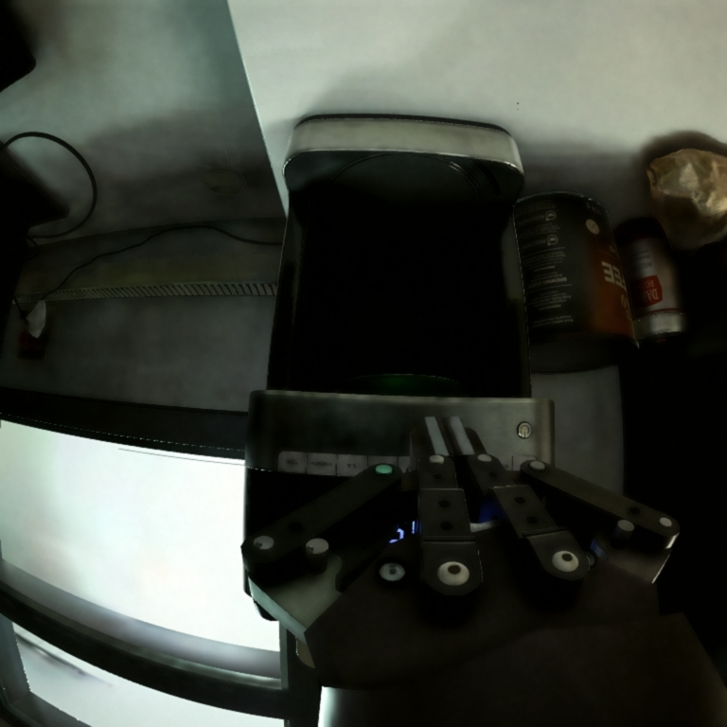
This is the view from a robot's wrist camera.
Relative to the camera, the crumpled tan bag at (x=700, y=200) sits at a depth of 0.209 metres.
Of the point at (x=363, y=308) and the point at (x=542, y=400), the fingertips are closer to the point at (x=542, y=400).
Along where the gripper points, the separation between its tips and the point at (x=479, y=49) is 0.086 metres.
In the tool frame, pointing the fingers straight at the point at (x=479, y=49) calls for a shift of 0.042 metres to the right and 0.237 metres up.
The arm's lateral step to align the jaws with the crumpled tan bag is 0.265 metres to the right.
